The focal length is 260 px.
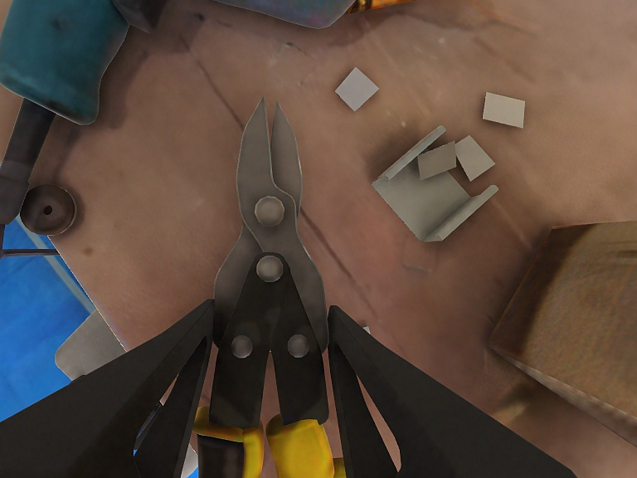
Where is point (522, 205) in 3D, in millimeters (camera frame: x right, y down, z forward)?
(126, -21, 193)

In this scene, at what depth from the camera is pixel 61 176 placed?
134 mm

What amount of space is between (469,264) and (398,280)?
0.154ft

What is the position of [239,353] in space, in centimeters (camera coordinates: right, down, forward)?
(-3.2, 4.4, 9.7)

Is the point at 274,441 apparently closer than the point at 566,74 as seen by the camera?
Yes

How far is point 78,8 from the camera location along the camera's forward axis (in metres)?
0.110

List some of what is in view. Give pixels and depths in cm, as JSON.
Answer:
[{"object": "teal power drill", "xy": [43, 53], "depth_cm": 10.7}, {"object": "small square grey scrap", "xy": [355, 90], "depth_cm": 17.0}, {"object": "small rectangular scrap", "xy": [513, 116], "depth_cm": 19.2}]

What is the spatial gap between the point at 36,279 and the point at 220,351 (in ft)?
3.492

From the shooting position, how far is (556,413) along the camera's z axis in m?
0.189

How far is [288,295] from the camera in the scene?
105mm

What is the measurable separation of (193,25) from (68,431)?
8.32 inches

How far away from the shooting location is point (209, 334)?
0.317ft

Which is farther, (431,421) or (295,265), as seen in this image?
(295,265)

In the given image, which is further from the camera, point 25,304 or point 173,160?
point 25,304

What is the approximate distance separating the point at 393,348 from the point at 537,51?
21.9 cm

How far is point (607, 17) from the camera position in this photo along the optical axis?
214mm

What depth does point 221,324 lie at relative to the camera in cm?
10.3

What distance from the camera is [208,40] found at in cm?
15.7
